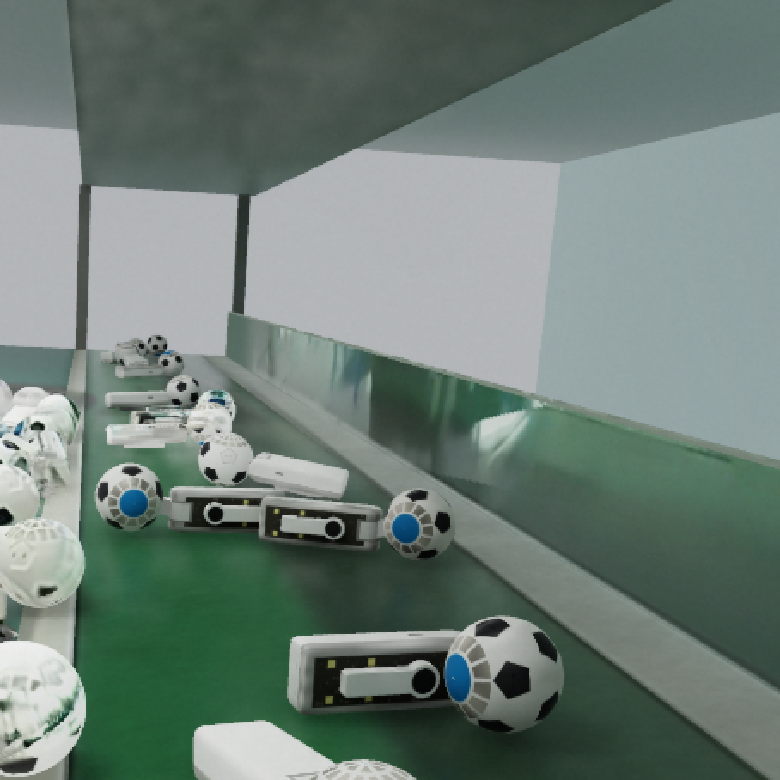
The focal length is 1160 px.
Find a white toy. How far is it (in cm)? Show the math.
Pixel: (516, 686)
Endpoints: (289, 675), (563, 675)
Apparent size = 563 - 289 = 274 px
Real size ~ 14.8 cm
Depth = focal length * real size / apparent size = 1160 * 14.8 / 274 = 62.7 cm
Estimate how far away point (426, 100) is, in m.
1.632
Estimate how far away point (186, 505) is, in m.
1.086
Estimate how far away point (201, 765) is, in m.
0.543
